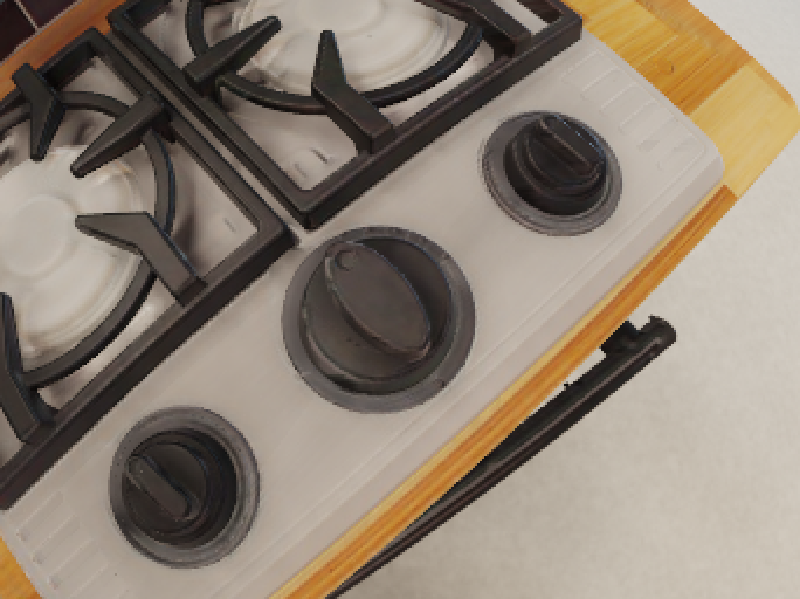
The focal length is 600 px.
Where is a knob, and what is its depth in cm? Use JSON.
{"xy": [373, 312], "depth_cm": 16.0}
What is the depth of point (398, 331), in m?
0.159
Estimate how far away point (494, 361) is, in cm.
17.9
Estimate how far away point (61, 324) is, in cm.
18.0
